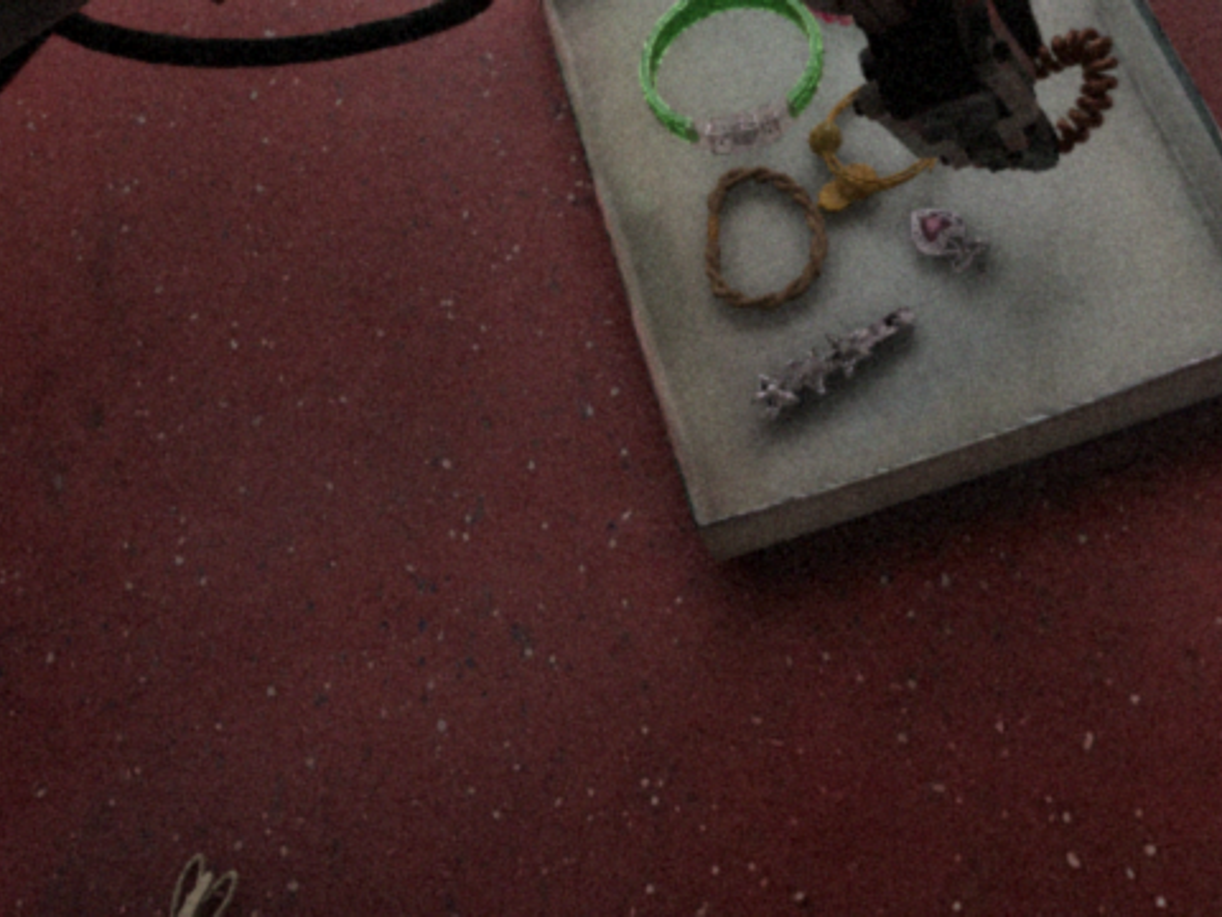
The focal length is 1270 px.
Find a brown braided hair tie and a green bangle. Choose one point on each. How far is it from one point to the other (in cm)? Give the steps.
Brown braided hair tie: at (716, 286), depth ≈ 48.3 cm
Green bangle: at (765, 126), depth ≈ 49.7 cm
Difference in the image plane ≈ 6.7 cm
Depth difference = 49.7 - 48.3 = 1.4 cm
Total distance = sqrt(difference in the image plane^2 + depth difference^2) = sqrt(6.7^2 + 1.4^2) = 6.8 cm
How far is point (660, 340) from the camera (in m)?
0.487
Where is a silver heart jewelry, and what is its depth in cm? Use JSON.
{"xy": [933, 225], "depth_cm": 47.1}
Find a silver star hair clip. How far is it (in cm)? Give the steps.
Position in the image: (805, 370)
Opposite edges: (757, 404), (910, 310)
Size in the image = sqrt((910 - 757)^2 + (404 - 310)^2) = 180 px
Actual size ≈ 6.5 cm
Depth = focal length * actual size / size in the image = 1270 * 6.5 / 180 = 45.9 cm
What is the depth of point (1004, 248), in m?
0.472
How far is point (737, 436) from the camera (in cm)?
46.5
